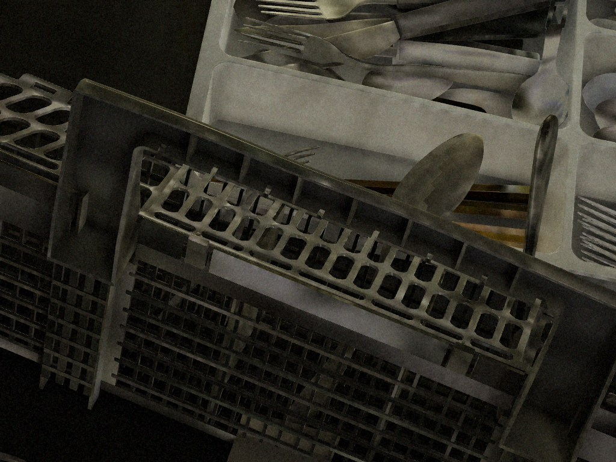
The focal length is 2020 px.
Seen from the camera, the fork at (327, 53) lies at a depth of 119.9 centimeters.
Comparing the chopstick at (503, 208) and the metal spoon at (446, 187), the more distant object is the chopstick.
In this image, the depth of the grey dishwasher cutlery basket at (94, 272) is roughly 96.0 centimeters.
